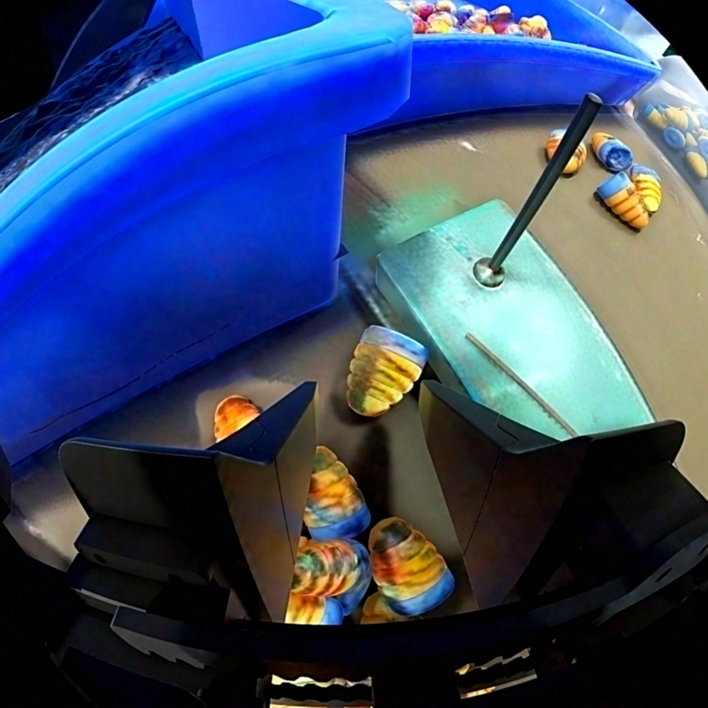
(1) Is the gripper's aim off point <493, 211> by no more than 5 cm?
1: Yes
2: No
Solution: 2: No
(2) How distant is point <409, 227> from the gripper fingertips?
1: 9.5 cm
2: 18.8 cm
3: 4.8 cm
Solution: 1: 9.5 cm
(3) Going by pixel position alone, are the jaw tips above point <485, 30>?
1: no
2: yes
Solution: 1: no
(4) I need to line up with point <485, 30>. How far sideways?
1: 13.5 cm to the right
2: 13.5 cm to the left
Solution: 1: 13.5 cm to the right
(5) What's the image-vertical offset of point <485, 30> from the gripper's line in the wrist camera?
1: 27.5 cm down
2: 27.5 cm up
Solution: 2: 27.5 cm up
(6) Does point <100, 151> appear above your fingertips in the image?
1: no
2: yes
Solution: 2: yes
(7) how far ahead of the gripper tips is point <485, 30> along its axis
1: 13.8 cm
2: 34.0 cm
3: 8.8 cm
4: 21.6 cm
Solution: 4: 21.6 cm
